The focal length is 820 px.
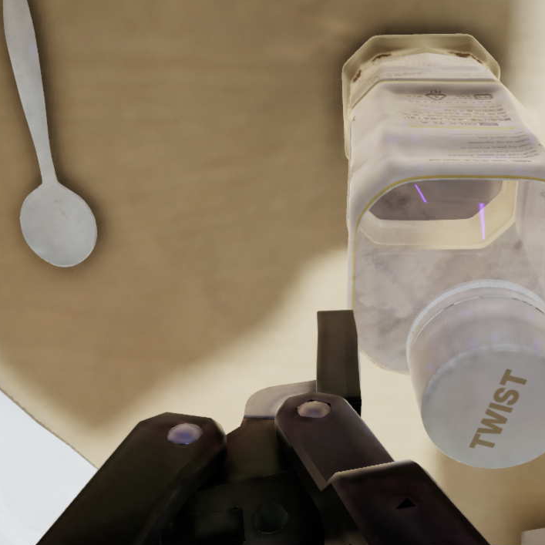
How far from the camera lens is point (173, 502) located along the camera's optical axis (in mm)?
103

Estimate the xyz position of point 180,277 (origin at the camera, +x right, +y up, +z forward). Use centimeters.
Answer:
(-4.4, -0.3, 39.4)

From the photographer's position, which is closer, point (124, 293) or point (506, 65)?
point (506, 65)

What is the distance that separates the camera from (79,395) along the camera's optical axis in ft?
1.41

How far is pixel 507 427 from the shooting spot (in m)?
0.16

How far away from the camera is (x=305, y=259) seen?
38.5 cm

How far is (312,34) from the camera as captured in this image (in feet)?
1.11

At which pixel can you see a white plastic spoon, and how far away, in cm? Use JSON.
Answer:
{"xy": [59, 210], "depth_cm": 38.0}

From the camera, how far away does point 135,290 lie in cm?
39.9

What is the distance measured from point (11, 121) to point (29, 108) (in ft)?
0.05

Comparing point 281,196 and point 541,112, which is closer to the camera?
point 541,112

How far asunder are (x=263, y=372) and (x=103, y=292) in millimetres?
88

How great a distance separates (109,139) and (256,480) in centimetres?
27.6

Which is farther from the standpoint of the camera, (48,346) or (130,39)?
(48,346)

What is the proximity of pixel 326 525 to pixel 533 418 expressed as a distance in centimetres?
6.8

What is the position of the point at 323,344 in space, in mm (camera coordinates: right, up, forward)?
(9, -13, 146)

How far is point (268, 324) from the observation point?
40.2 cm

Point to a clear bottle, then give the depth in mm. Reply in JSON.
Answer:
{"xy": [453, 135], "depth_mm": 215}

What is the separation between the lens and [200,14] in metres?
0.34
